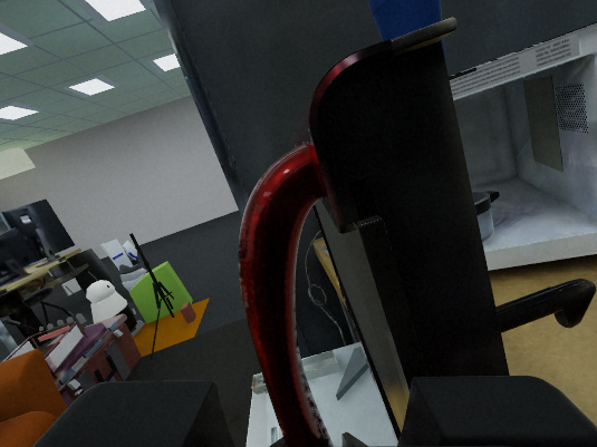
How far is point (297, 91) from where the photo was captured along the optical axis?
2.749 ft

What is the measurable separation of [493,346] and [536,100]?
554 millimetres

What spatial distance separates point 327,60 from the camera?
0.830m

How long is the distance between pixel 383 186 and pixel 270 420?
0.735 metres

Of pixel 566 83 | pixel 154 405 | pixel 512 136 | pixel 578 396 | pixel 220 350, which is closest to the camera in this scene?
pixel 154 405

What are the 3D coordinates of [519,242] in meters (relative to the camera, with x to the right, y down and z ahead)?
(0.297, 0.025, 0.409)

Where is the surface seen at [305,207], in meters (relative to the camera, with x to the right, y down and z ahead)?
(0.002, -0.004, 0.085)

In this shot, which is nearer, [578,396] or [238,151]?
[578,396]

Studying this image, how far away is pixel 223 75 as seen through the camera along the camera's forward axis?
81.0 centimetres

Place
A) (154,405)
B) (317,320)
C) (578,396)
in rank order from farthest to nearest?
(317,320) → (578,396) → (154,405)

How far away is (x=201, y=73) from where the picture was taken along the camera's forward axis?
0.803m

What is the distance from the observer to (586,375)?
270 millimetres

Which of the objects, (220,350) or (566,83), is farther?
(220,350)

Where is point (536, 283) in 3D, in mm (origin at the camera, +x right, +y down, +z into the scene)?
(316, 80, 405)

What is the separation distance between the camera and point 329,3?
80.3cm

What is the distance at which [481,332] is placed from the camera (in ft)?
0.266

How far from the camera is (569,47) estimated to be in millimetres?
322

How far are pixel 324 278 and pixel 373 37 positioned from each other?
69.6 centimetres

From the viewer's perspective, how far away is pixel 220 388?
154.9 centimetres

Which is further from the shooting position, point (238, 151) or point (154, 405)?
point (238, 151)

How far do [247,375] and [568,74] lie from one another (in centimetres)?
164.8

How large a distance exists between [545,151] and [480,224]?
19.8cm
